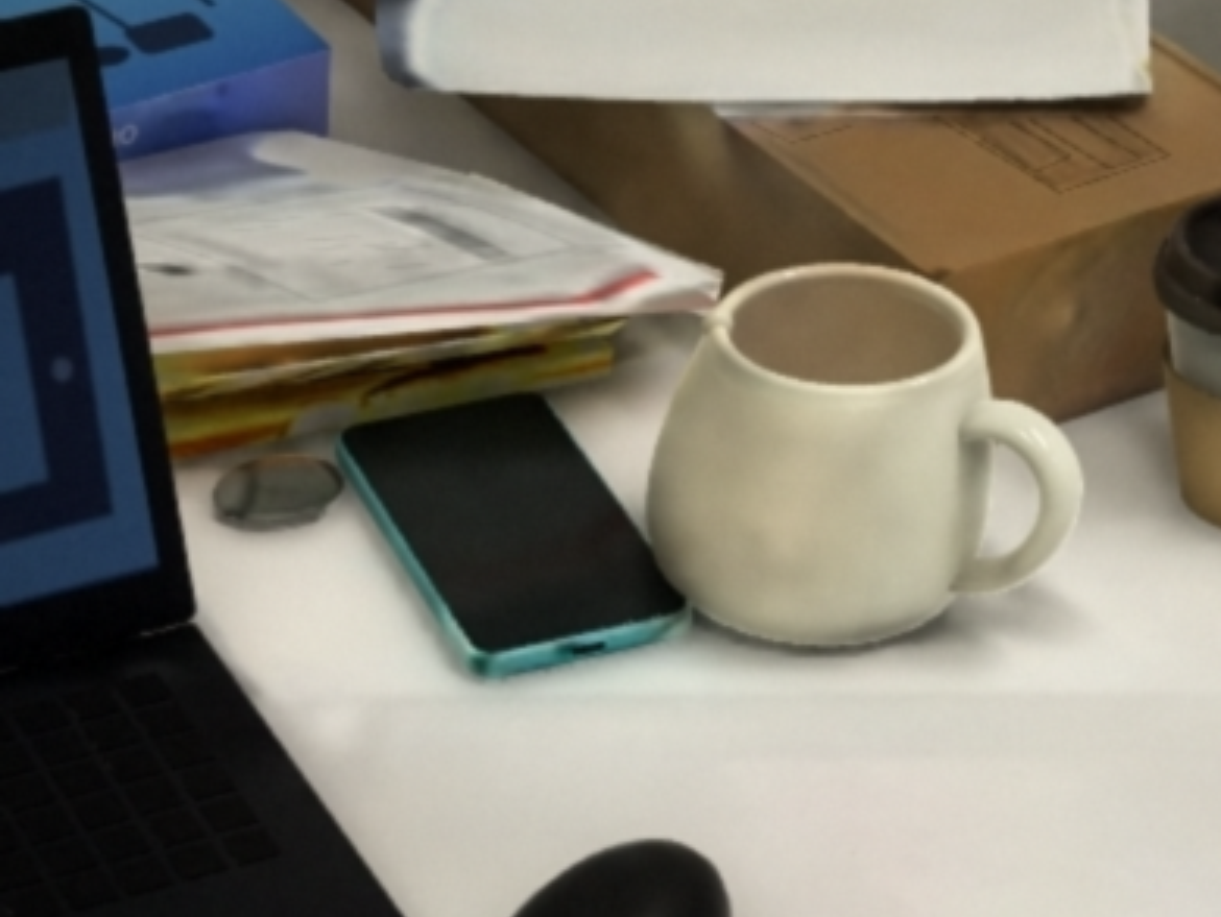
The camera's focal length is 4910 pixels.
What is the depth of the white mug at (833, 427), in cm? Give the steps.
True span ≈ 13.0 cm
Opposite edges: (770, 272), (914, 626)
Span in pixels = √((914 - 770)² + (626 - 272)²) = 382 px
Depth = focal length · true span / span in pixels = 4910 · 13.0 / 382 = 167.1 cm
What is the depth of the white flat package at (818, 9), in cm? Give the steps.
True span ≈ 29.7 cm
Opposite edges: (375, 9), (1148, 9)
Span in pixels = 1148 - 375 = 773 px
Depth = focal length · true span / span in pixels = 4910 · 29.7 / 773 = 188.7 cm
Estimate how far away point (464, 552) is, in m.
1.688
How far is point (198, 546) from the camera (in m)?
1.706
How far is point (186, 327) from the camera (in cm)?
169.4
